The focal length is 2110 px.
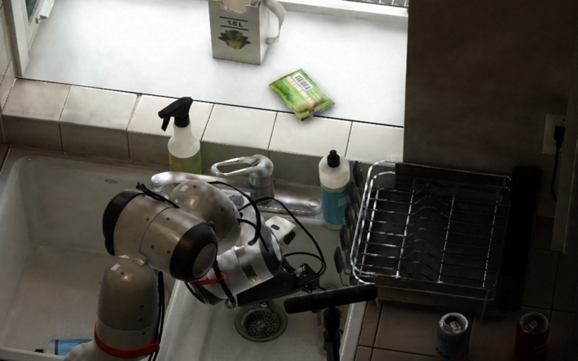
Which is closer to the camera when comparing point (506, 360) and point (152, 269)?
point (152, 269)

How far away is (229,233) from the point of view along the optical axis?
3829 mm

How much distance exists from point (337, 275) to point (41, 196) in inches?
26.49

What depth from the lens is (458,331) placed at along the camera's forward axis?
13.244ft

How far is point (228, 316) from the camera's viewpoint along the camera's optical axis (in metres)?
4.47

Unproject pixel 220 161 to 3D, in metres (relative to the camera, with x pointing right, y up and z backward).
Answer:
(-0.145, 0.040, -4.463)

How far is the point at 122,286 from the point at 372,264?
771 millimetres

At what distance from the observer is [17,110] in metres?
4.50

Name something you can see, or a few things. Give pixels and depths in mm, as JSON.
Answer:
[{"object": "red can", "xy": [535, 330], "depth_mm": 4036}, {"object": "green packet", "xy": [310, 96], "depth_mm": 4478}, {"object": "dish rack cutlery holder", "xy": [526, 183], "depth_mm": 4303}, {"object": "blue can", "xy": [449, 330], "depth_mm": 4039}, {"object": "spray bottle", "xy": [185, 150], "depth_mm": 4347}, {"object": "white pitcher", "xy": [241, 21], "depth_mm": 4480}]

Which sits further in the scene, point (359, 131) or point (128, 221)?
point (359, 131)

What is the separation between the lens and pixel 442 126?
4247 mm

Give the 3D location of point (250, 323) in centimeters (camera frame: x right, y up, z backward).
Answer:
(-8.2, -30.5, -448.2)

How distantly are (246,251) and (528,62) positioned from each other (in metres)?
0.66

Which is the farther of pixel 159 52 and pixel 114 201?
pixel 159 52

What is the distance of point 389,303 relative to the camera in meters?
4.23

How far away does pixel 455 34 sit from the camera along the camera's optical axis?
4.05 meters

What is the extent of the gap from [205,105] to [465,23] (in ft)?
2.33

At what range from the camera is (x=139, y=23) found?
183.69 inches
